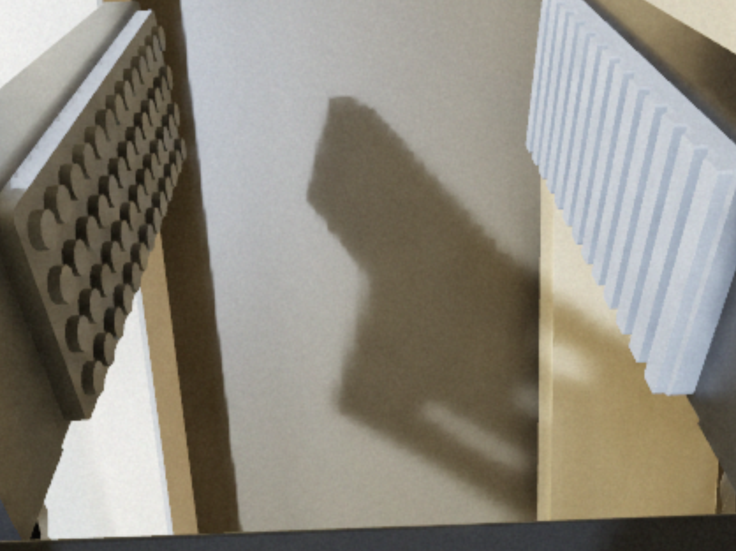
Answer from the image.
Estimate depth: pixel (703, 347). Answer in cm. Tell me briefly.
The range from the camera to pixel (703, 347) is 6.1 centimetres.

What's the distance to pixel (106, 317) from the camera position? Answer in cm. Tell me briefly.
The depth of pixel (106, 317) is 6.9 centimetres.

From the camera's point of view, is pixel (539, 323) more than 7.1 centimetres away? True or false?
True.

